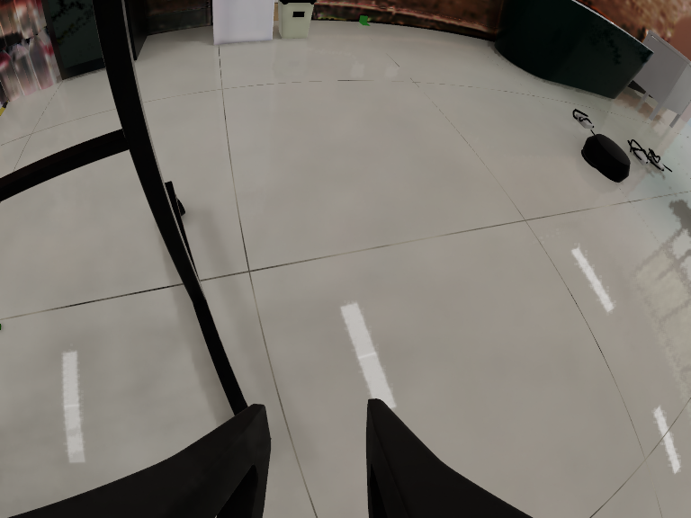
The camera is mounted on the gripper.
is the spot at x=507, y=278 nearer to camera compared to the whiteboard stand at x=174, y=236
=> No
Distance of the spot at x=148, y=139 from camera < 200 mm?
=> No
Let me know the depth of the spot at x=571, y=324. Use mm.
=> Roughly 762 mm
